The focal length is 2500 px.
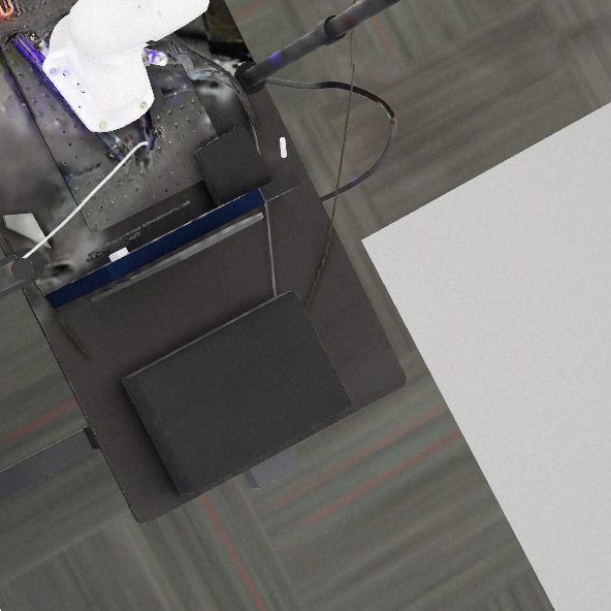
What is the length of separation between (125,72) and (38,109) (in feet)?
0.630

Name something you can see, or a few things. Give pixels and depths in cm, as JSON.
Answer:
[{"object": "long blue panel", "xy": [191, 231], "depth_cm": 444.6}, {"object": "light grey wedge", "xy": [12, 221], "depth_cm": 450.8}]

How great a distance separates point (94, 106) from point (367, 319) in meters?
0.670

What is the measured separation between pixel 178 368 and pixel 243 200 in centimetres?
32.5

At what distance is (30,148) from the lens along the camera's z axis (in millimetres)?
4547

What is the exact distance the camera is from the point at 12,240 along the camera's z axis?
4517 millimetres

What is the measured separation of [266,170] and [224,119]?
131 mm

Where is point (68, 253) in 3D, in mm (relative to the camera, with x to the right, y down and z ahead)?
(-431, -95, 4551)

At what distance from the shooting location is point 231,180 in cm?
462.4

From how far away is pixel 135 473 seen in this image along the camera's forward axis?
4.550 metres

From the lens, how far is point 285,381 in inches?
180.00

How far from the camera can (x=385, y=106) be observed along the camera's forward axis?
16.159 ft

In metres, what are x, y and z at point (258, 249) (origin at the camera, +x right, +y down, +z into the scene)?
(-0.088, -0.105, 4.678)

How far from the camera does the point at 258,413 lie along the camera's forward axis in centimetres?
454.7

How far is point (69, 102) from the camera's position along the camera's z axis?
4528mm
